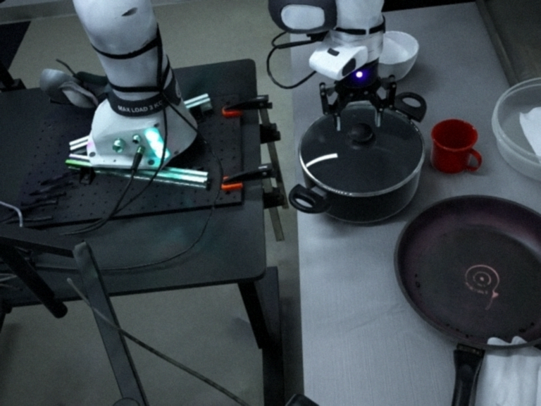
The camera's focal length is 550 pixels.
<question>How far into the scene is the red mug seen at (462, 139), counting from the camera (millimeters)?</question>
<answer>1184 mm.</answer>
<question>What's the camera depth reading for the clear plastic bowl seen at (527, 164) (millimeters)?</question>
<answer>1104 mm.</answer>
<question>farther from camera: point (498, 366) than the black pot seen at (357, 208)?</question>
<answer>Nope.</answer>
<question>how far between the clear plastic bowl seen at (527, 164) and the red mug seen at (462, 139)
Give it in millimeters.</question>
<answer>143 mm.</answer>
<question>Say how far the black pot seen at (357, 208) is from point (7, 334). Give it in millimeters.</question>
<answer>1666 mm.</answer>
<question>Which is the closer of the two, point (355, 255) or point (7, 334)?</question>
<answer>Point (355, 255).</answer>
